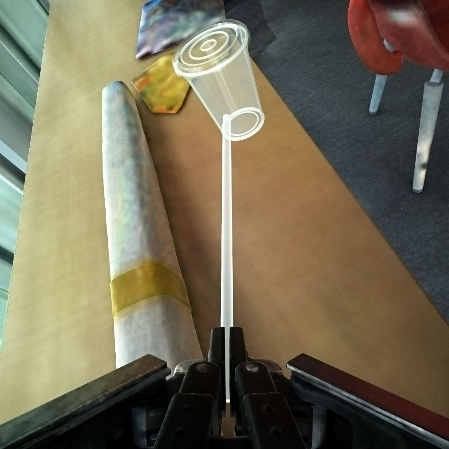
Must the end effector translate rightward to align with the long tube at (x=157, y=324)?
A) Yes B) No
B)
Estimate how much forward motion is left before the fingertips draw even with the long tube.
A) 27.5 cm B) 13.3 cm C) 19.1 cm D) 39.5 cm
B)
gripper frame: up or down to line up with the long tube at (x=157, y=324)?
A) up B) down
B)
